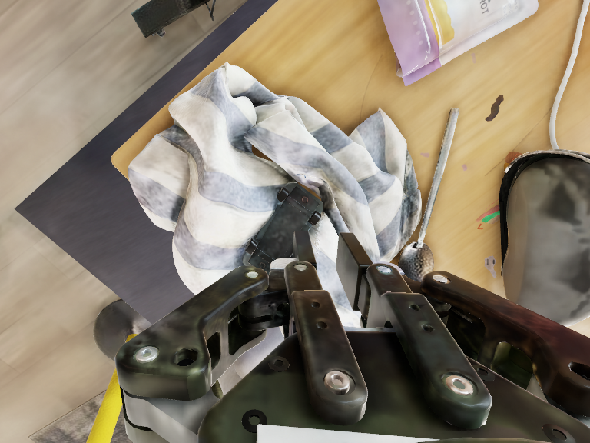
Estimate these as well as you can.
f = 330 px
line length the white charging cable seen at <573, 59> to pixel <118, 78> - 109.7 centimetres.
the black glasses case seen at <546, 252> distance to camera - 27.9 centimetres.
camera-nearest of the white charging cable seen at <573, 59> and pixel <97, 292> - The white charging cable seen at <573, 59>.
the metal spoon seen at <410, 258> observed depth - 31.5 centimetres.
